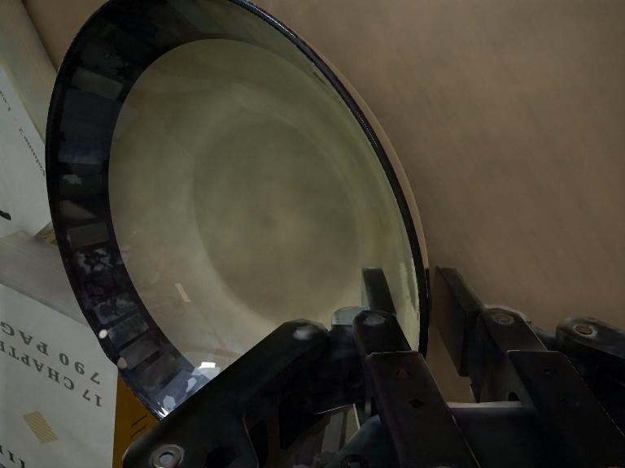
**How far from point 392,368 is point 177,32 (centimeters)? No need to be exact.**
15 cm

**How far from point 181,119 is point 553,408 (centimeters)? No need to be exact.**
20 cm

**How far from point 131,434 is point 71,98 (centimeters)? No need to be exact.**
24 cm

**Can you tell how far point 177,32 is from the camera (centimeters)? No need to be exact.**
18 cm

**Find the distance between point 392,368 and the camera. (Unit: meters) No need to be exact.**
0.10 m

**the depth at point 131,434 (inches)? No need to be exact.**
13 in

